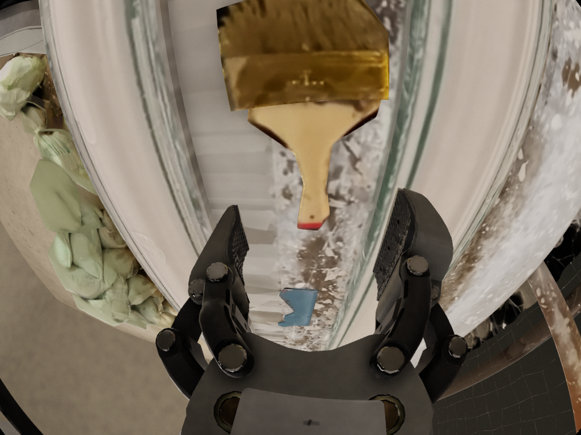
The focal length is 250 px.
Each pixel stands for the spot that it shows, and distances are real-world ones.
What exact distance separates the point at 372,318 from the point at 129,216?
1.028ft

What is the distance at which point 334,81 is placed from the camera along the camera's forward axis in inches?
5.05

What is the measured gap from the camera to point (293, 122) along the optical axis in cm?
15.1

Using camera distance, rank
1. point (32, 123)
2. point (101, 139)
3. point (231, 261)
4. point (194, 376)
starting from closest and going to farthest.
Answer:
point (194, 376) < point (231, 261) < point (101, 139) < point (32, 123)

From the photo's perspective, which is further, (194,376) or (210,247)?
(210,247)

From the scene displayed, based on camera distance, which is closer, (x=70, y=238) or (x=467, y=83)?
(x=467, y=83)

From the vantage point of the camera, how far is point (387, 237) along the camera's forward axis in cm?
10.8

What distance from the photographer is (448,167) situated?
0.15 meters

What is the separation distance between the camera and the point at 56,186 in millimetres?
960

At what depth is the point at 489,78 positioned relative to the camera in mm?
97

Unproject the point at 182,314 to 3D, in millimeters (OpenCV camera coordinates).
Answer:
(-42, 37, 85)

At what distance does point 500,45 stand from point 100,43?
25.3cm

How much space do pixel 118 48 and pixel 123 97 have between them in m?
0.04

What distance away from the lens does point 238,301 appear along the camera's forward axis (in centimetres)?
9.4

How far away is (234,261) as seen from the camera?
97mm

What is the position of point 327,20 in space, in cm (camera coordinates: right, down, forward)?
(2.1, -11.1, 10.7)

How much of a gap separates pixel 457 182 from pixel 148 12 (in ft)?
0.79
